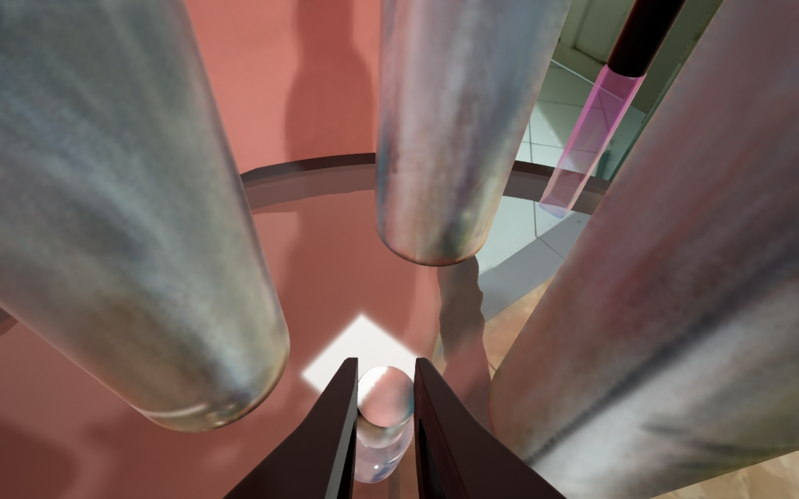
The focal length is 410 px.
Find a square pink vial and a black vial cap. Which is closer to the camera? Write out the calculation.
Square pink vial: pixel (575, 176), depth ~ 22.8 cm
Black vial cap: pixel (647, 34), depth ~ 16.9 cm
Comparison: 16.9 < 22.8
Answer: black vial cap
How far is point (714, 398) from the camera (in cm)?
7.7
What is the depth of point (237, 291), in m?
0.121
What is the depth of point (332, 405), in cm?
7.9
